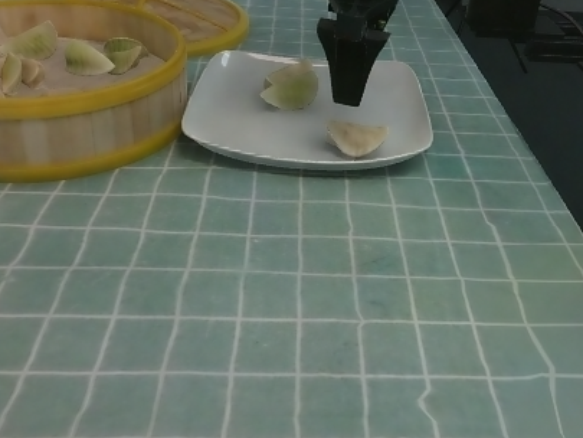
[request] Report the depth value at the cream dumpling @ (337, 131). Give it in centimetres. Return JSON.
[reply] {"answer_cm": 62.0}
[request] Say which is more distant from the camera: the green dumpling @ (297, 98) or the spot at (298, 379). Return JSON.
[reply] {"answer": "green dumpling @ (297, 98)"}
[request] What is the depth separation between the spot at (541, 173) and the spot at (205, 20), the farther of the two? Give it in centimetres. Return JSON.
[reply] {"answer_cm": 23.8}
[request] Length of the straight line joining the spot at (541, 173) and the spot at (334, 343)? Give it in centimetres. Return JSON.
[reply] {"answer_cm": 30.6}
